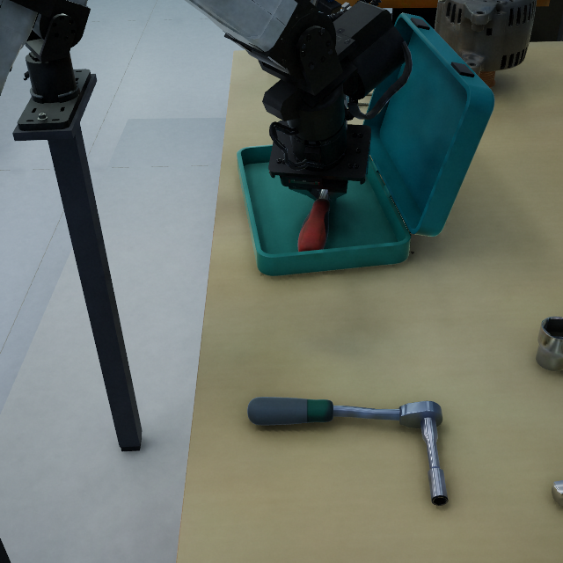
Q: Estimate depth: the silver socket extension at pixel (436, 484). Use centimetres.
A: 53.2 centimeters
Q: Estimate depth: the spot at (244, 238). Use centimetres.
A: 81.7 centimeters
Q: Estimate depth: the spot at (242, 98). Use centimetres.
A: 112.6 centimeters
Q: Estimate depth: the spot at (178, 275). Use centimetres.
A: 201.9 centimeters
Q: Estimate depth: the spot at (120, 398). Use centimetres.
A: 143.4 centimeters
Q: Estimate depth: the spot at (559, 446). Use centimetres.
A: 57.4 centimeters
